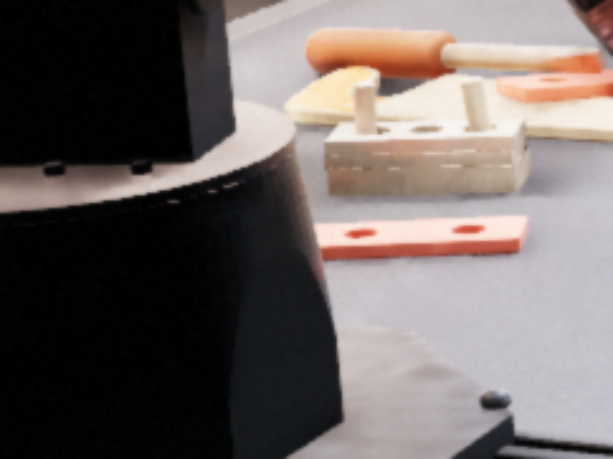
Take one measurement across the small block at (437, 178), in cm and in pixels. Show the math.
Physical size ≈ 7.3 cm
Edges: (329, 191), (531, 168)
Size in the image = √((531 - 329)² + (191 - 168)²) = 203 px
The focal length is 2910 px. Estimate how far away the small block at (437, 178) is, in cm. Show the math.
Depth = focal length · physical size / size in the image = 2910 · 7.3 / 203 = 104.6 cm
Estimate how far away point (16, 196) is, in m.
0.670
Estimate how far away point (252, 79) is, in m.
1.261
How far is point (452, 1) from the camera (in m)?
1.397
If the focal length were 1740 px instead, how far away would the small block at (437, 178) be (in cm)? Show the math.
Depth = focal length · physical size / size in the image = 1740 · 7.3 / 203 = 62.6 cm
